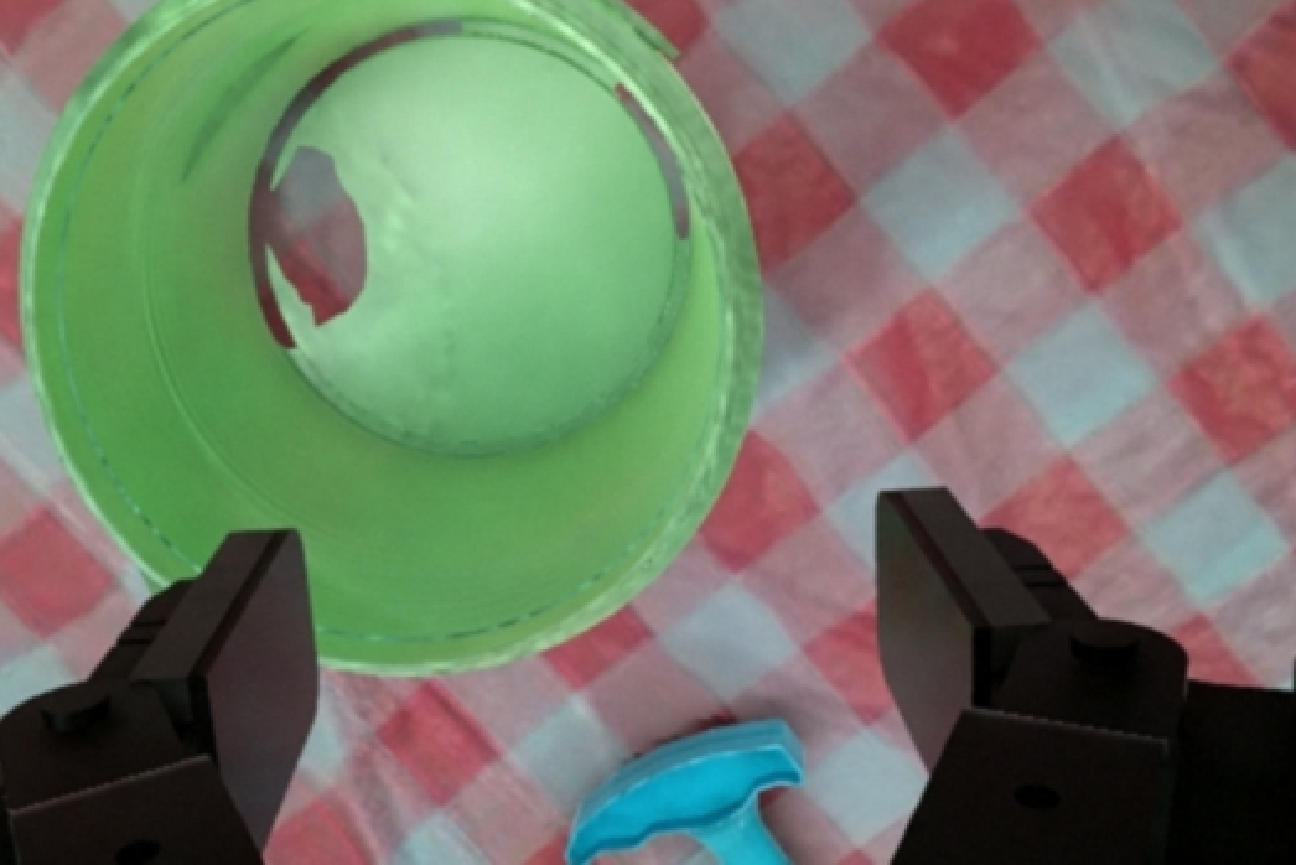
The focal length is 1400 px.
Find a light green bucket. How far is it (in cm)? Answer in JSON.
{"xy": [434, 544], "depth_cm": 33.6}
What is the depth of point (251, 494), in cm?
32.6
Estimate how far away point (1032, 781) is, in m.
0.08
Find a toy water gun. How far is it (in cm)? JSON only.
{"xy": [685, 772], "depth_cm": 39.6}
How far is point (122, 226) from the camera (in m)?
0.30
